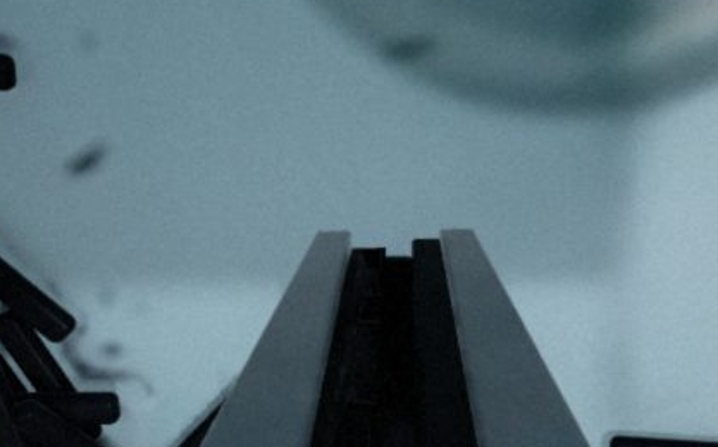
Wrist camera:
From the lens, pixel (x=303, y=267) is about 3 inches away.
The distance from the camera to pixel (x=477, y=286) is 3 inches.
The distance of pixel (x=45, y=375) from pixel (x=396, y=415) is about 3 inches.
Of pixel (x=35, y=317) and pixel (x=476, y=279), the camera is closer to pixel (x=476, y=279).
The image puts pixel (x=45, y=375) at a depth of 5 inches.
The camera is separated from pixel (x=396, y=415) by 3 inches.
The camera sees pixel (x=314, y=281) at a depth of 3 inches.
